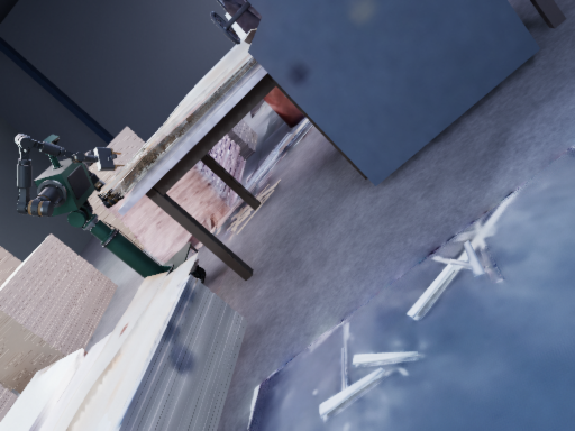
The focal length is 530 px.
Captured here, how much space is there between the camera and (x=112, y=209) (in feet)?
14.320

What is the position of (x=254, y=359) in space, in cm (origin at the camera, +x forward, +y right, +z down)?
(229.5, -14.3, 62.3)

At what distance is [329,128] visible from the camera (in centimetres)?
241.4

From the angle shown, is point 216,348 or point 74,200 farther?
point 74,200

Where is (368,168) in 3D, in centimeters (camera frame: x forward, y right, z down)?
(249.7, 38.3, -21.9)

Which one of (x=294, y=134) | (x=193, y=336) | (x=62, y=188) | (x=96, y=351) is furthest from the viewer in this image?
(x=294, y=134)

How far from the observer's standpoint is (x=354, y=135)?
242.8 cm

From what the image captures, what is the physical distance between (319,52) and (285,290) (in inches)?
43.55

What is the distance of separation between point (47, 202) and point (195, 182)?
1496 millimetres

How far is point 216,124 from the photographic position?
2.673 m

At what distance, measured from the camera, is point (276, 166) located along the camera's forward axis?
441.4 centimetres

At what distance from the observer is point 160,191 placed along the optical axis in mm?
2826

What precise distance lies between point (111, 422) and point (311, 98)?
1.526 meters

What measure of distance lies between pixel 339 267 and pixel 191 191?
2.249 metres

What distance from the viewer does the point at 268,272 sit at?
2885mm

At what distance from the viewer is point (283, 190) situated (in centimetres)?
378.2

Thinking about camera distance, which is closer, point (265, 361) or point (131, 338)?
point (265, 361)

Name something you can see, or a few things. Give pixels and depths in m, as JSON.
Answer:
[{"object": "white veneer sheet", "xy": [144, 337], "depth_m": 2.300}, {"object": "wide veneer sheet", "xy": [237, 52], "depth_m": 2.698}]
